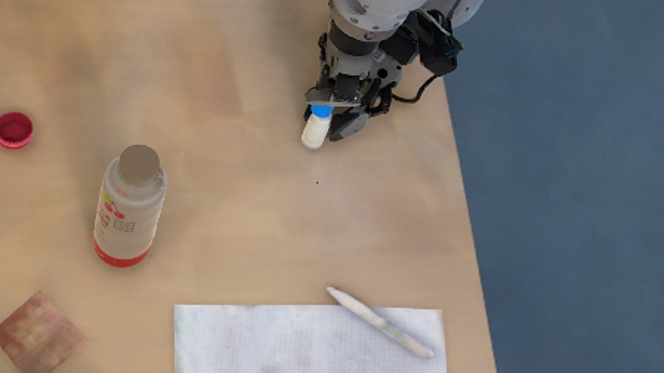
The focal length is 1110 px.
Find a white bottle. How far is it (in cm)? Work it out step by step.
Pixel: (136, 175)
Edge pixels: (99, 198), (159, 213)
Apparent size = √((159 − 99)² + (213 − 198)²) = 62 px
True size ≈ 6.0 cm
Distance = focal length × true size ÷ apparent size = 1110 × 6.0 ÷ 62 = 107.4 cm
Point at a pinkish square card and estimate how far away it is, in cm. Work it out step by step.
Pixel: (22, 335)
Edge pixels: (15, 310), (61, 364)
Apparent size = √((61 − 15)² + (364 − 310)²) = 71 px
True size ≈ 7.3 cm
Distance = focal length × true size ÷ apparent size = 1110 × 7.3 ÷ 71 = 114.1 cm
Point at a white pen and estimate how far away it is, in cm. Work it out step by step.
Pixel: (394, 333)
Edge pixels: (326, 287), (431, 356)
Apparent size = √((431 − 326)² + (356 − 287)²) = 126 px
True size ≈ 13.6 cm
Distance = focal length × true size ÷ apparent size = 1110 × 13.6 ÷ 126 = 119.8 cm
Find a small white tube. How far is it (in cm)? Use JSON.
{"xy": [314, 130], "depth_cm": 129.5}
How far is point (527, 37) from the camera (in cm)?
251.3
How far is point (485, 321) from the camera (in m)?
1.26
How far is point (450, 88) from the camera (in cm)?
237.7
